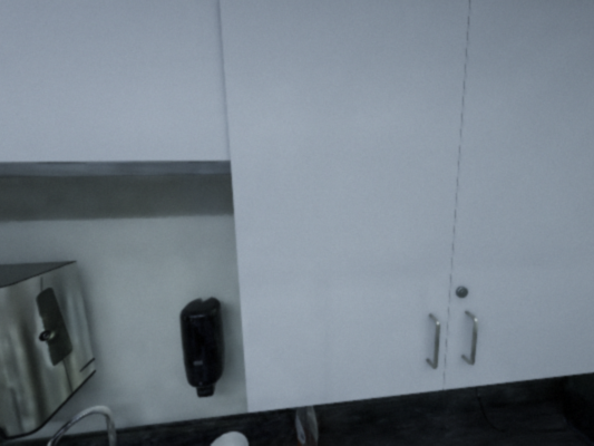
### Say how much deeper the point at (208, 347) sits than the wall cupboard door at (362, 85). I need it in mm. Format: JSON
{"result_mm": 295}

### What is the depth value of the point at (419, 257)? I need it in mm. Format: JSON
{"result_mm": 428}

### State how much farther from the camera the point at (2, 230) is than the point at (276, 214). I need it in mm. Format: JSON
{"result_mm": 313}

